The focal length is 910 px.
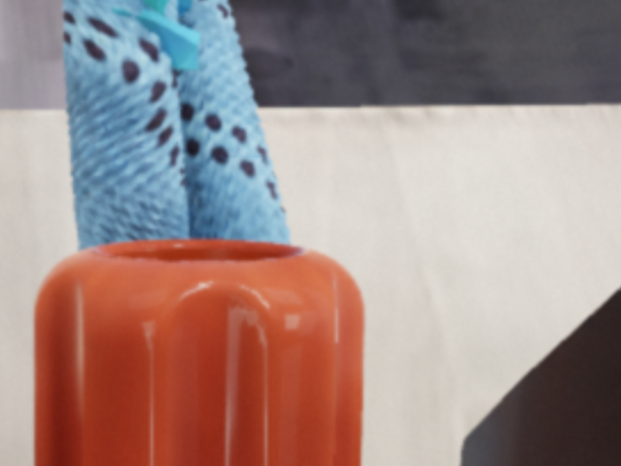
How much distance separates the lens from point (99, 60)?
0.294ft

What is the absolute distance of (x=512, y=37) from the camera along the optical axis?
1526mm

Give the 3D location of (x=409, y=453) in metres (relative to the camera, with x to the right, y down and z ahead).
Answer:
(0.020, 0.044, 0.185)

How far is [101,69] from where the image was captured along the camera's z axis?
8.9 cm

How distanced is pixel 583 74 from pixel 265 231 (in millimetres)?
1545

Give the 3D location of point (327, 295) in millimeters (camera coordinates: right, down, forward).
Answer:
(1, 5, 72)

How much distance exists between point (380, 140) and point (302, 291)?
0.15m

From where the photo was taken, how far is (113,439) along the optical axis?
0.07m

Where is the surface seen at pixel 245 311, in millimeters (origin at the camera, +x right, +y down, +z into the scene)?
(-5, 6, 68)

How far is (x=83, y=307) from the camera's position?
0.07m

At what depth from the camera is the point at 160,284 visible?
6.8 cm

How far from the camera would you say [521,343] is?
0.678 ft

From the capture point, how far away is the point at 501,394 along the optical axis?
19.9 cm

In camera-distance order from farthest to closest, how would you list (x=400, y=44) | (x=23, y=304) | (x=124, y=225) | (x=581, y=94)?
(x=581, y=94) > (x=400, y=44) > (x=23, y=304) > (x=124, y=225)

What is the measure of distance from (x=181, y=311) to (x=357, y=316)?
0.02 meters

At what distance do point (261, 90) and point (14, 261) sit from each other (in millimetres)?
1136

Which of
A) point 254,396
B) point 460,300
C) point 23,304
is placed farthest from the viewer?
point 460,300

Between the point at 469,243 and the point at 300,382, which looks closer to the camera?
the point at 300,382

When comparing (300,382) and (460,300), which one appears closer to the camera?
(300,382)

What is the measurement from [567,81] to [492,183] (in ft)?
4.55

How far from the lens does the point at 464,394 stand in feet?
0.64

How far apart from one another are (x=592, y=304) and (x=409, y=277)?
0.05m
